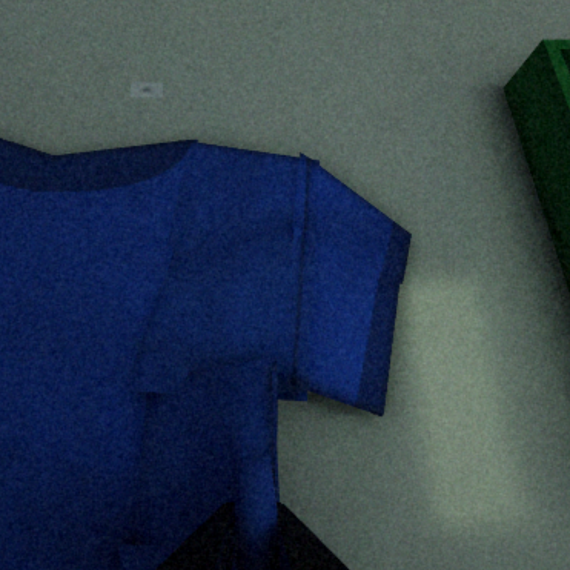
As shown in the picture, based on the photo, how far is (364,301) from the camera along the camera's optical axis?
0.701 ft

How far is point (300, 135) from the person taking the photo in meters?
0.259

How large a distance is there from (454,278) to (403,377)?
6.4 centimetres

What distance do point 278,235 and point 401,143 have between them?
0.372ft

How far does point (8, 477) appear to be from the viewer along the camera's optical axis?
0.594 ft

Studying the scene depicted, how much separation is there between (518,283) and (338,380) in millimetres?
126

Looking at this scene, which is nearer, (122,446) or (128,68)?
(122,446)

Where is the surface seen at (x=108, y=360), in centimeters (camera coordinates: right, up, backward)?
(-8.6, -3.6, -20.0)

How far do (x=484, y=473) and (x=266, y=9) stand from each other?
12.26 inches

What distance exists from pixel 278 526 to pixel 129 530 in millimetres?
91

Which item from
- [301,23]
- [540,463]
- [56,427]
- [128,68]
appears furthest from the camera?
[301,23]

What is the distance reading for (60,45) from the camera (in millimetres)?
259

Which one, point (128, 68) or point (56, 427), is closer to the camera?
point (56, 427)

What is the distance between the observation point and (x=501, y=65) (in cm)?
29.5

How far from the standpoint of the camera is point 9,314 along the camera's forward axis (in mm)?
201

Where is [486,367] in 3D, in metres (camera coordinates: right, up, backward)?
(0.102, -0.042, -0.228)

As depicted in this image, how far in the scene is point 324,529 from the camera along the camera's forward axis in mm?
196

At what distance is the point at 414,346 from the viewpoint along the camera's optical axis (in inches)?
8.93

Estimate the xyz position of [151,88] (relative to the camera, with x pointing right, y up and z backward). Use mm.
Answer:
(-86, 125, -257)

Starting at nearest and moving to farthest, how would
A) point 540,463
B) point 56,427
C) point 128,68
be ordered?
1. point 56,427
2. point 540,463
3. point 128,68

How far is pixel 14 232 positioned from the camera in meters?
0.213

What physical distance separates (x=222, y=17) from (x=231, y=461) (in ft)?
0.919

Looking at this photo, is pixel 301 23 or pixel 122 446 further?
pixel 301 23
